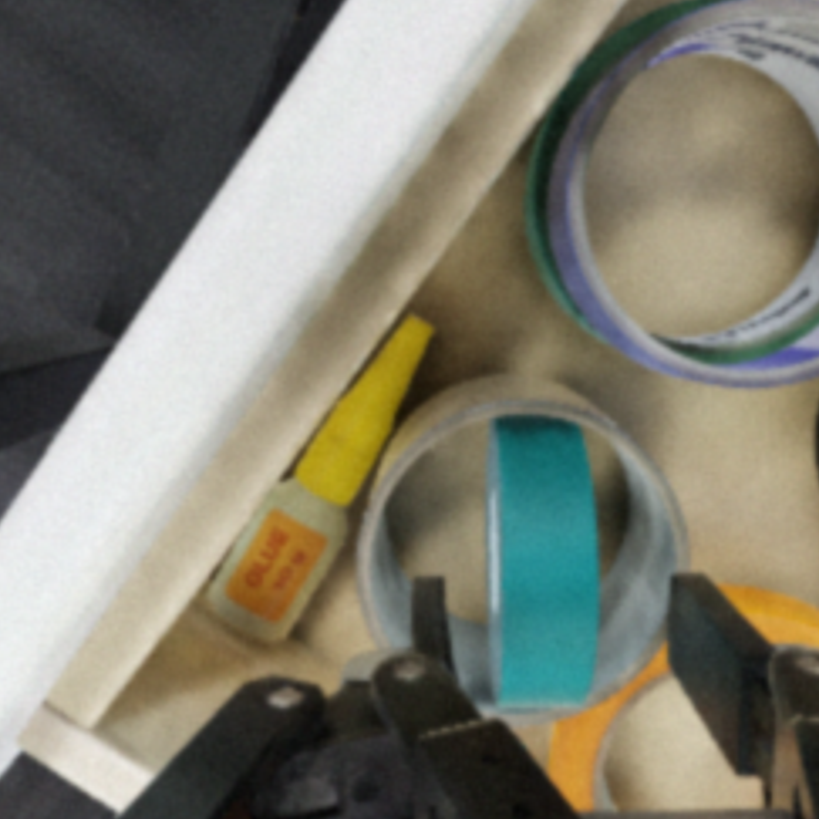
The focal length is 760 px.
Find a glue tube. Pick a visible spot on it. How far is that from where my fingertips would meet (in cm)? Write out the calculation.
Where the fingertips would meet: at (559, 616), depth ~ 16.4 cm
Glue tube: at (257, 594), depth ~ 21.8 cm
Forward = object depth - fingertip depth = 21.8 - 16.4 = 5.4 cm
Right of the fingertips ~ -7.6 cm
Down from the fingertips ~ 1.0 cm
Total distance = sqrt(forward**2 + right**2 + down**2) = sqrt(5.4**2 + (-7.6)**2 + 1.0**2) = 9.4 cm
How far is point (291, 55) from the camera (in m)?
0.896
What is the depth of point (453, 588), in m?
0.233
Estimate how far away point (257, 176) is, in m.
0.114
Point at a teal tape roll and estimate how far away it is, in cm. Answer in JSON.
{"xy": [561, 527], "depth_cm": 15.8}
